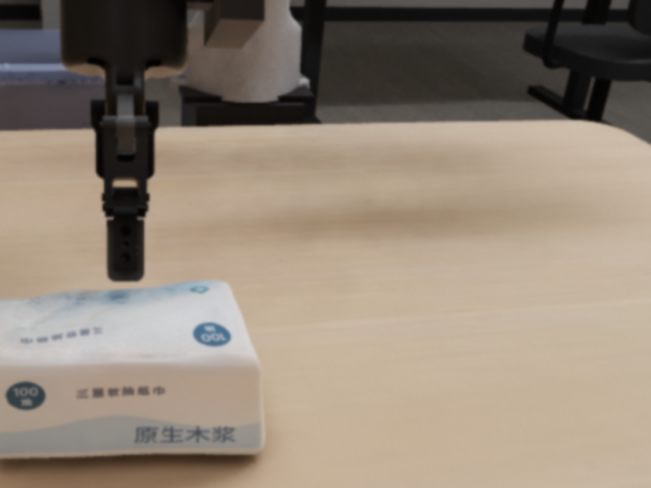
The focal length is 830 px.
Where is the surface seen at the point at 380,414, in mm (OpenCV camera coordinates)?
(35, 107, 527)

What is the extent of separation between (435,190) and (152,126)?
17.00 inches

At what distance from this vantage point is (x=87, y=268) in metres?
0.65

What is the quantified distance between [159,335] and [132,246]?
65mm

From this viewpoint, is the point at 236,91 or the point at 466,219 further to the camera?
the point at 236,91

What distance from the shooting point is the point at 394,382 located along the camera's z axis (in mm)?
559

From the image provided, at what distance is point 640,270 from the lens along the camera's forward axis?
74.3 cm

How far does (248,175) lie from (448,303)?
11.05 inches

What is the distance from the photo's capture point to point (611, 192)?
0.90 metres

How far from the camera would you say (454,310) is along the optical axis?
0.65 meters

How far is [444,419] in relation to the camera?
0.53 metres

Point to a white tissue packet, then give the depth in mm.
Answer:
(70, 351), 429 mm

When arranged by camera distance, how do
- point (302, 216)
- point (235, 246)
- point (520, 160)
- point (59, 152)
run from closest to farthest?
point (235, 246)
point (302, 216)
point (59, 152)
point (520, 160)

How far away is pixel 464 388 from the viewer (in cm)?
56.1

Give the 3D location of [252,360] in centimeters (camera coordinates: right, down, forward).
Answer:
(-3.9, 6.3, 44.8)

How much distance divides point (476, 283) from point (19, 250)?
37.5 cm

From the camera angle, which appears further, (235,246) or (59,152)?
(59,152)

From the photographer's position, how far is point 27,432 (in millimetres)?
437
